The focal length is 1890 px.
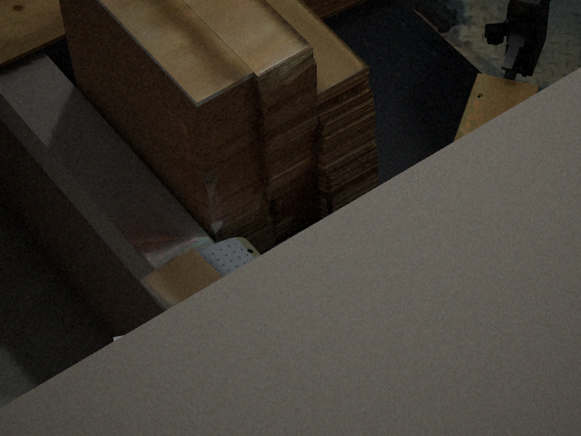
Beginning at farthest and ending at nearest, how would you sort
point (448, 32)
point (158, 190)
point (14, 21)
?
point (448, 32) > point (14, 21) > point (158, 190)

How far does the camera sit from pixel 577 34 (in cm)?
418.5

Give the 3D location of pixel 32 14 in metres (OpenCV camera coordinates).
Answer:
(-0.409, -0.321, 3.002)

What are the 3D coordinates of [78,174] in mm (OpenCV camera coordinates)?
(-316, -64, 2821)

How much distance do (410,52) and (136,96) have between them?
578 mm

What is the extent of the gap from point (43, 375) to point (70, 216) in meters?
0.274

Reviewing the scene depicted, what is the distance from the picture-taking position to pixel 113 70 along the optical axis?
9.020ft

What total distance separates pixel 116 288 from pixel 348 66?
0.530 m

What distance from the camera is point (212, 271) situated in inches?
105.68

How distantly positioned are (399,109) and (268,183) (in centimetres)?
38.8

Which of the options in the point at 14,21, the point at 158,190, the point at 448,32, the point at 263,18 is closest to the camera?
the point at 263,18

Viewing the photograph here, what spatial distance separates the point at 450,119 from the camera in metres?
3.016

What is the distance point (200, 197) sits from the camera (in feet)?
8.903

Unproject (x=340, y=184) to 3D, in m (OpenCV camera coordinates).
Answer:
(0.075, -0.049, 2.823)

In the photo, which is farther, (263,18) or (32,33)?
(32,33)

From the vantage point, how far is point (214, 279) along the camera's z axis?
2675 mm

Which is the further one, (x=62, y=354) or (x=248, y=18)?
(x=62, y=354)

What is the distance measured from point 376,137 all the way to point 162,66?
0.544m

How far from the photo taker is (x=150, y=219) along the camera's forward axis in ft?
9.074

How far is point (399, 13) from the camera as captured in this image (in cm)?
316.5

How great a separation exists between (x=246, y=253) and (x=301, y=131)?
0.640 feet

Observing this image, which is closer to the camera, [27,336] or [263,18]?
[263,18]

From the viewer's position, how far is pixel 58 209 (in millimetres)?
2977
